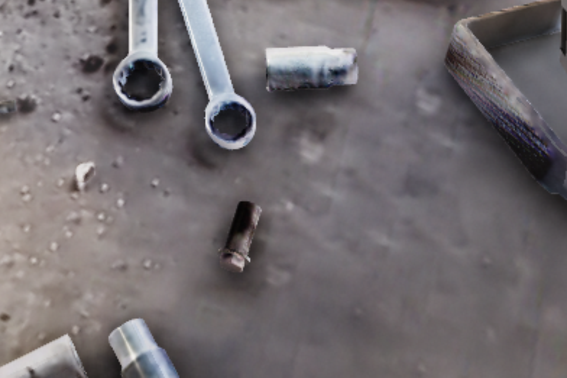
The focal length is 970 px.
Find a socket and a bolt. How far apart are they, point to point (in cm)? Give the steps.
Socket: at (324, 60), depth: about 45.4 cm
Bolt: at (245, 213), depth: about 43.2 cm
Gap in the image plane: about 8.0 cm
Depth gap = 45.4 - 43.2 = 2.2 cm
Distance = sqrt(gap in the image plane^2 + depth gap^2) = sqrt(8.0^2 + 2.2^2) = 8.3 cm
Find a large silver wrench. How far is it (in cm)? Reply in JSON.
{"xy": [217, 77], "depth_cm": 46.9}
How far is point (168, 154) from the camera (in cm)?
46.1
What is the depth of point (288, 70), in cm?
45.4
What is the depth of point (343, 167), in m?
0.451
